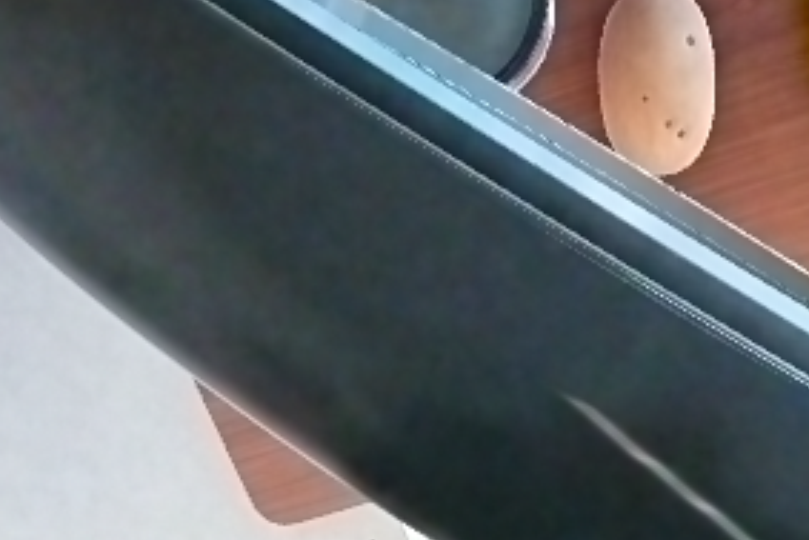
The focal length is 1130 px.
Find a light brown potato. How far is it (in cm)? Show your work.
Location: (641, 107)
Opposite edges: (601, 78), (714, 78)
Span in the image = 714 - 601 = 113 px
True span ~ 3.5 cm
Distance = focal length * true span / span in the image = 1130 * 3.5 / 113 = 35.0 cm
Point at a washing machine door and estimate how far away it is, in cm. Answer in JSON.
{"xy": [112, 52], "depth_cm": 7.0}
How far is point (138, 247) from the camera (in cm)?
7.4
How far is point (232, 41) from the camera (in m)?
0.067
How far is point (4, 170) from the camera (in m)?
0.080
